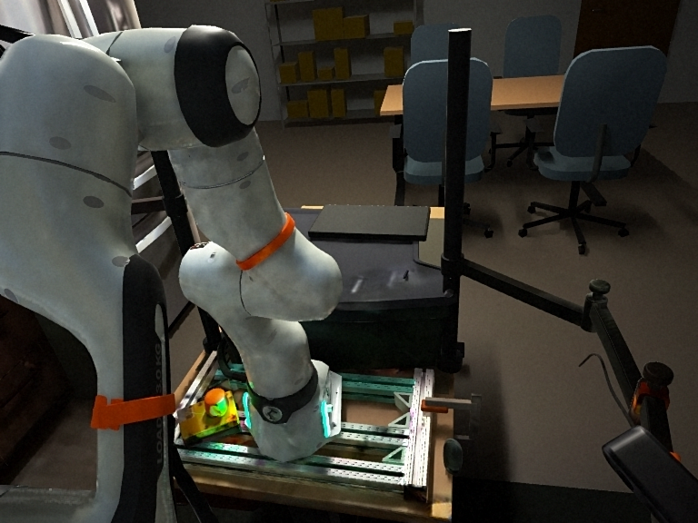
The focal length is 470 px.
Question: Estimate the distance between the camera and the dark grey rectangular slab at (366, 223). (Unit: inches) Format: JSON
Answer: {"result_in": 47.2}

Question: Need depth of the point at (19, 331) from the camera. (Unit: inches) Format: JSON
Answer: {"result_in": 68.3}

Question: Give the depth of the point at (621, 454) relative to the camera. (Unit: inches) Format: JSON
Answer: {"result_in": 13.1}

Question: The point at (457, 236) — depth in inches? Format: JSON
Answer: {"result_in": 34.2}

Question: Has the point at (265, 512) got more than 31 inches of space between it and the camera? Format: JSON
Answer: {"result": true}

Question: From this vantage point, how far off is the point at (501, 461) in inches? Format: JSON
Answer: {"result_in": 65.0}

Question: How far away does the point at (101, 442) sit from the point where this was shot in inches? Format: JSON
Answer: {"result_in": 11.6}

